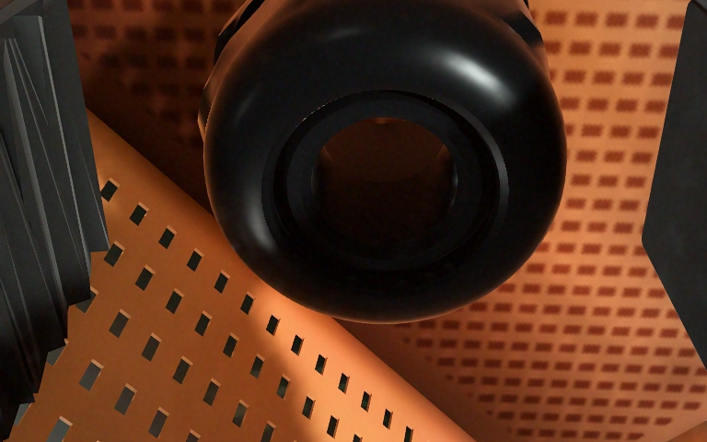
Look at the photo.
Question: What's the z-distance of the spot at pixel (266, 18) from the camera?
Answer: Around 83 mm.

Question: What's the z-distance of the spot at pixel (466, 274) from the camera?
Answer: Around 86 mm.

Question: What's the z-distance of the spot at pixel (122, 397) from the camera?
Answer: Around 166 mm.

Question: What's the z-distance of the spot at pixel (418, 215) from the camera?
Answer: Around 91 mm.

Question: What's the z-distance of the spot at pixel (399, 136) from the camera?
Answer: Around 123 mm.

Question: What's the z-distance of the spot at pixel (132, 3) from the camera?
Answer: Around 120 mm.

